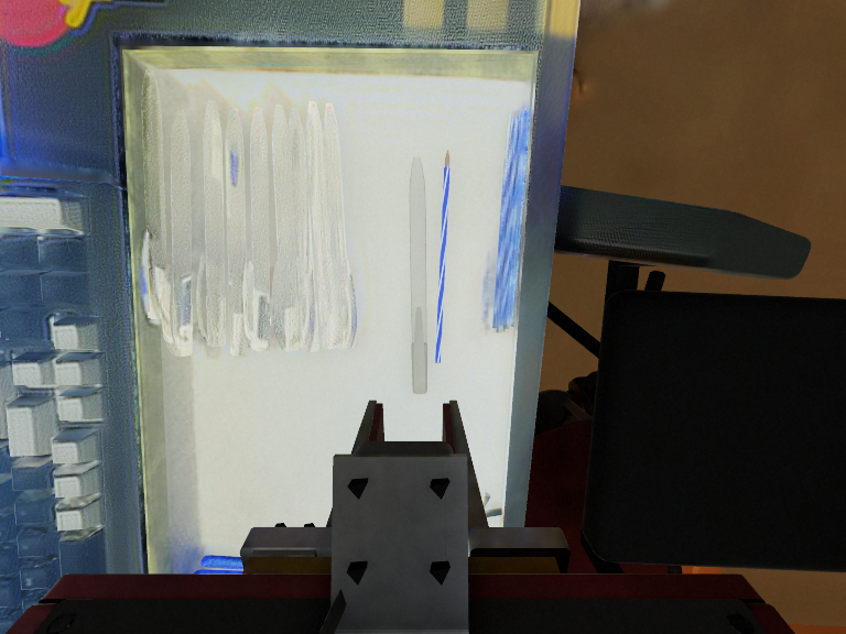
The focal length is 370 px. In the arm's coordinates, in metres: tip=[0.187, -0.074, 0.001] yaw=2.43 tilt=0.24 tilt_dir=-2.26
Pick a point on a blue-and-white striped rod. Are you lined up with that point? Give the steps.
Blue-and-white striped rod: pixel (437, 339)
Spot straight below the gripper: (415, 393)
Offset right in the picture ≈ 0.013 m
Offset up in the picture ≈ 0.032 m
Picture right, in the arm's axes = (cos(yaw), sin(yaw)) = (cos(2.43), sin(2.43)) = (-0.757, 0.653)
Picture up, in the arm's axes = (-sin(yaw), cos(yaw)) = (-0.653, -0.757)
Move = offset right × picture right + offset up × picture up = 0.013 × (-0.757, 0.653) + 0.032 × (-0.653, -0.757) = (-0.031, -0.016) m
New position = tip + move = (0.187, -0.074) + (-0.031, -0.016) = (0.156, -0.090) m
Length of the move = √((-0.031)² + (-0.016)²) = 0.035 m
Lined up (within 0.02 m)? 0.035 ≥ 0.02, so no
